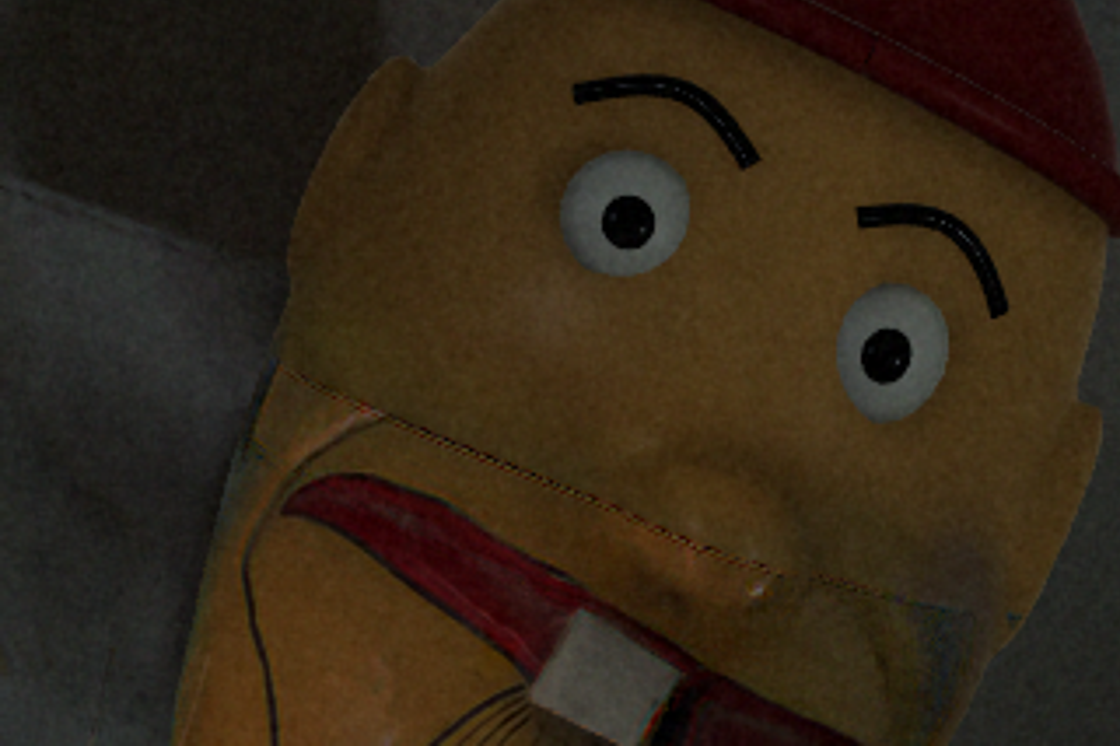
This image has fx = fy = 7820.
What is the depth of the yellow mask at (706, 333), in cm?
163.9
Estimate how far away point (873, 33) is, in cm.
158.7
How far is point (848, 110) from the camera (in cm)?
158.6
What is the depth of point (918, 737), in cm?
160.9
